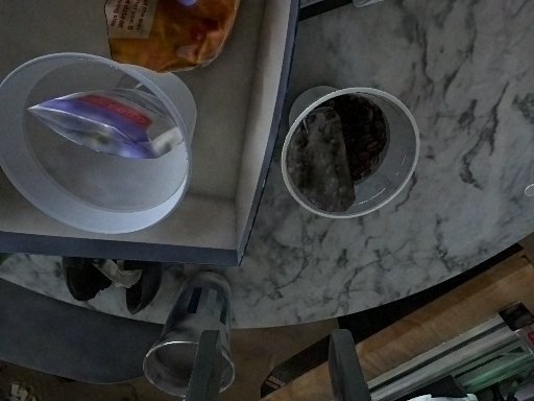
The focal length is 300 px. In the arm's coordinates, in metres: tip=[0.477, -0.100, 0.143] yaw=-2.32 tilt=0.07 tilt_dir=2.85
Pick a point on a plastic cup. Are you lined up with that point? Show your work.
Plastic cup: pixel (326, 180)
Where the gripper would land: (263, 147)
Error right in the image ≈ 0.044 m
Error up in the image ≈ 0.015 m (measured in the arm's xy plane; from this camera angle, the point appears below the landing spot)
Image right, in the arm's axes = (cos(yaw), sin(yaw)) = (cos(-2.32), sin(-2.32)) = (-0.681, -0.732)
Image up, in the arm's axes = (-sin(yaw), cos(yaw)) = (0.732, -0.681)
Move = error right * image right + error up * image up = 0.044 * (-0.681, -0.732) + 0.015 * (0.732, -0.681) = (-0.019, -0.042) m
Target = tip + move = (0.477, -0.100) + (-0.019, -0.042) = (0.458, -0.142) m
Distance to move = sqrt((-0.019)^2 + (-0.042)^2) = 0.046 m
Lined up (within 0.02 m)? 0.046 >= 0.02, so no
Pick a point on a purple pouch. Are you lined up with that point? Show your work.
Purple pouch: pixel (121, 128)
Where the gripper would land: (263, 147)
Error right in the image ≈ -0.097 m
Error up in the image ≈ 0.054 m
Image right, in the arm's axes = (cos(yaw), sin(yaw)) = (cos(-2.32), sin(-2.32)) = (-0.681, -0.732)
Image up, in the arm's axes = (-sin(yaw), cos(yaw)) = (0.732, -0.681)
Move = error right * image right + error up * image up = -0.097 * (-0.681, -0.732) + 0.054 * (0.732, -0.681) = (0.106, 0.034) m
Target = tip + move = (0.477, -0.100) + (0.106, 0.034) = (0.583, -0.066) m
Distance to move = sqrt(0.106^2 + 0.034^2) = 0.111 m
Lined up (within 0.02 m)? 0.111 >= 0.02, so no
